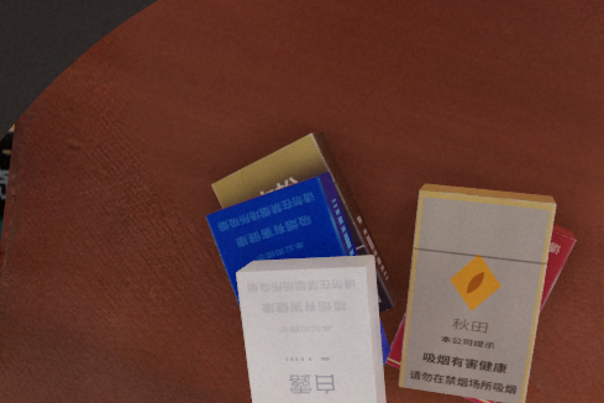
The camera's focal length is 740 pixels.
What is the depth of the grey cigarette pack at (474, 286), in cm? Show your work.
True span ≈ 9.0 cm
Edges: (459, 395), (488, 190)
Span in the image = √((488 - 459)² + (395 - 190)²) = 207 px
Depth = focal length · true span / span in the image = 740 · 9.0 / 207 = 32.2 cm
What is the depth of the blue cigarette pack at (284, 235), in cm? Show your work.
True span ≈ 5.8 cm
Edges: (222, 259), (343, 213)
Span in the image = √((343 - 222)² + (259 - 213)²) = 129 px
Depth = focal length · true span / span in the image = 740 · 5.8 / 129 = 33.3 cm
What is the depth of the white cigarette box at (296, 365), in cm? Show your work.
True span ≈ 5.8 cm
Edges: (248, 369), (382, 358)
Span in the image = √((382 - 248)² + (369 - 358)²) = 134 px
Depth = focal length · true span / span in the image = 740 · 5.8 / 134 = 32.0 cm
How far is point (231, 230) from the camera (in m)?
0.328
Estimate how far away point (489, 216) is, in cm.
30.3
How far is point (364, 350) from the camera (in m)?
0.304
